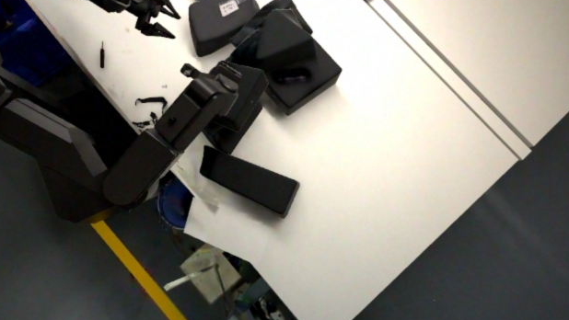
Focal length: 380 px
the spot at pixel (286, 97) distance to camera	125.2 cm.
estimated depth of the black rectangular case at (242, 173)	122.7 cm.
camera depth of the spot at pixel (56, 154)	78.2 cm.
